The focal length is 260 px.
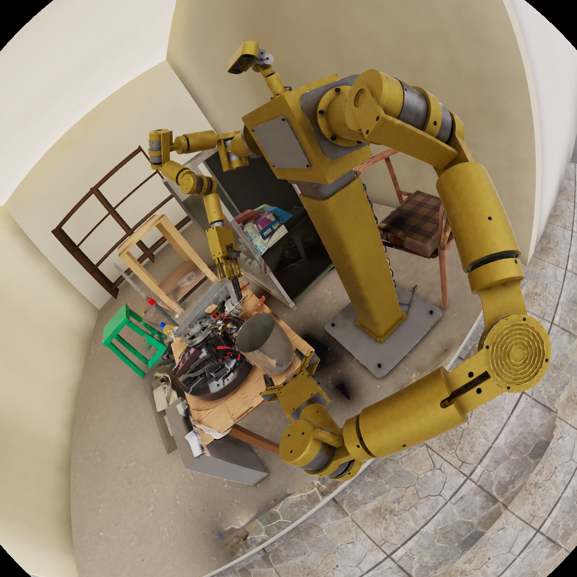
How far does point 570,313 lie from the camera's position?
0.738 metres

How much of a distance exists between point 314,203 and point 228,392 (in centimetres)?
65.2

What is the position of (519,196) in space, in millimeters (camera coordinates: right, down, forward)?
(1114, -457, 864)

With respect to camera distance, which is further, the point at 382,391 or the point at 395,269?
the point at 395,269

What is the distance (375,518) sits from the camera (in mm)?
681

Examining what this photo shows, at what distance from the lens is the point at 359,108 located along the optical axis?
0.891 feet

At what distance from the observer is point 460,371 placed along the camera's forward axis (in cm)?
20.6

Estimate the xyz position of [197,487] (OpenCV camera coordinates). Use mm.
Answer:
(-462, 1004, 1001)

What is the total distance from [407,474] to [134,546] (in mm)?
1580

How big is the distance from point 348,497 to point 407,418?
3.030 ft

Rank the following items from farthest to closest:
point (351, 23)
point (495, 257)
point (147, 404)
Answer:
point (147, 404) > point (351, 23) > point (495, 257)

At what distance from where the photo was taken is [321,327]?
139.9cm

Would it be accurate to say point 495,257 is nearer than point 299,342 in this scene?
Yes

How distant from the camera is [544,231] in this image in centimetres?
108.3

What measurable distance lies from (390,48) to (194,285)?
7.630ft

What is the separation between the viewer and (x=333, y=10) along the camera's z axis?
83.3 cm

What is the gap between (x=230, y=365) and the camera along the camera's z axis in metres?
0.783
